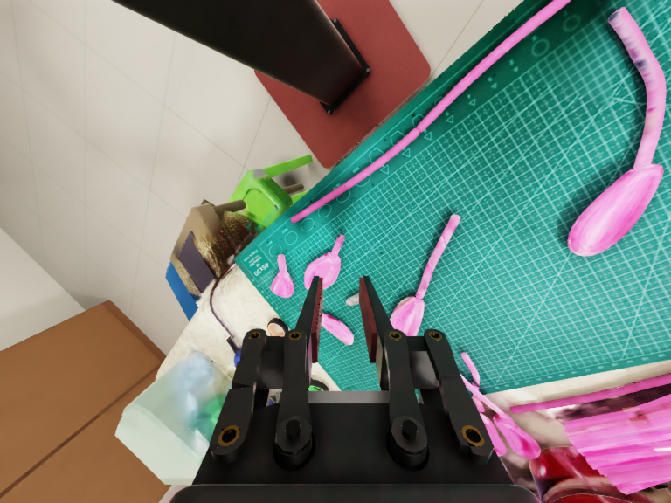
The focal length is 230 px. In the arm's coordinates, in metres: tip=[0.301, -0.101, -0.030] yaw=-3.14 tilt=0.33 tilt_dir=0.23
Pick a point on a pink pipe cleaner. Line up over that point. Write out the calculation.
Pink pipe cleaner: at (478, 72)
Where the gripper would land: (360, 256)
Offset right in the image ≈ 0.078 m
Offset up in the image ≈ 0.155 m
Image right, in the arm's axes = (cos(yaw), sin(yaw)) = (cos(-3.14), sin(-3.14)) = (-1.000, -0.002)
Image up, in the arm's axes = (-sin(yaw), cos(yaw)) = (0.002, -1.000)
Move = offset right · image right + offset up · image up = 0.078 · (-1.000, -0.002) + 0.155 · (0.002, -1.000) = (-0.078, -0.155) m
Target = tip + move = (0.301, -0.101) + (-0.078, -0.155) = (0.223, -0.256) m
Length of the move = √((-0.078)² + (-0.155)²) = 0.174 m
Lined up to begin with (within 0.02 m)? 0.174 ≥ 0.02, so no
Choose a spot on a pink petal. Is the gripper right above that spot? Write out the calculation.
Pink petal: at (322, 265)
Where the gripper would land: (360, 256)
Offset right in the image ≈ -0.040 m
Offset up in the image ≈ -0.013 m
Image right, in the arm's axes = (cos(yaw), sin(yaw)) = (cos(-3.14), sin(-3.14)) = (-1.000, -0.002)
Image up, in the arm's axes = (-sin(yaw), cos(yaw)) = (0.002, -1.000)
Move = offset right · image right + offset up · image up = -0.040 · (-1.000, -0.002) + (-0.013) · (0.002, -1.000) = (0.040, 0.013) m
Target = tip + move = (0.301, -0.101) + (0.040, 0.013) = (0.341, -0.088) m
Length of the move = √(0.040² + 0.013²) = 0.042 m
Lined up (within 0.02 m)? 0.042 ≥ 0.02, so no
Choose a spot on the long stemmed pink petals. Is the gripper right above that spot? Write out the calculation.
Long stemmed pink petals: at (501, 422)
Where the gripper would land: (360, 256)
Offset right in the image ≈ 0.171 m
Offset up in the image ≈ -0.173 m
Image right, in the arm's axes = (cos(yaw), sin(yaw)) = (cos(-3.14), sin(-3.14)) = (-1.000, -0.002)
Image up, in the arm's axes = (-sin(yaw), cos(yaw)) = (0.002, -1.000)
Move = offset right · image right + offset up · image up = 0.171 · (-1.000, -0.002) + (-0.173) · (0.002, -1.000) = (-0.171, 0.173) m
Target = tip + move = (0.301, -0.101) + (-0.171, 0.173) = (0.130, 0.072) m
Length of the move = √((-0.171)² + 0.173²) = 0.243 m
Lined up (within 0.02 m)? 0.243 ≥ 0.02, so no
